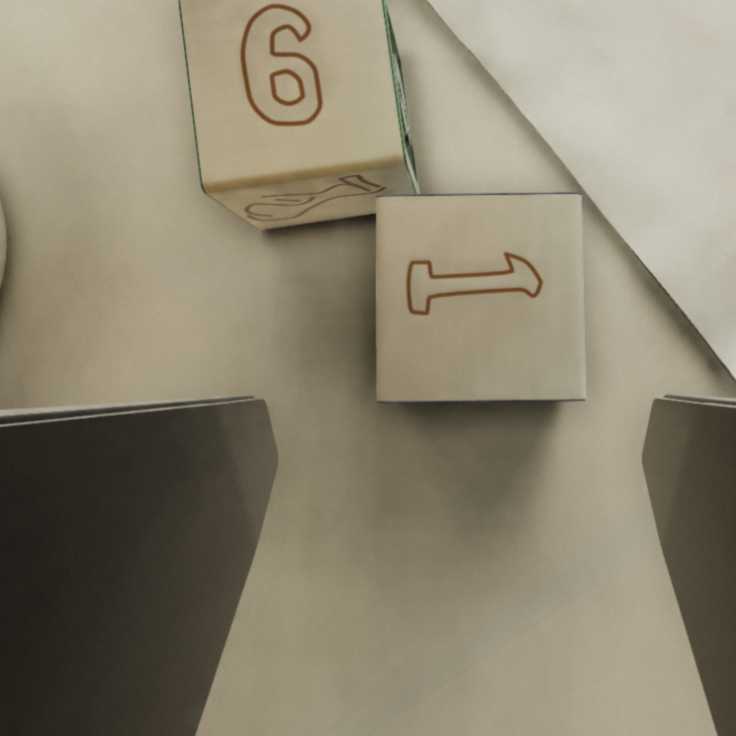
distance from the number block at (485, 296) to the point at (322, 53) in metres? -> 0.04 meters
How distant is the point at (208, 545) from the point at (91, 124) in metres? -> 0.10 meters
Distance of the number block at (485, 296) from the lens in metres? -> 0.11 meters
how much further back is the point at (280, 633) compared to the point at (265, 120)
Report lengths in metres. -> 0.03 meters
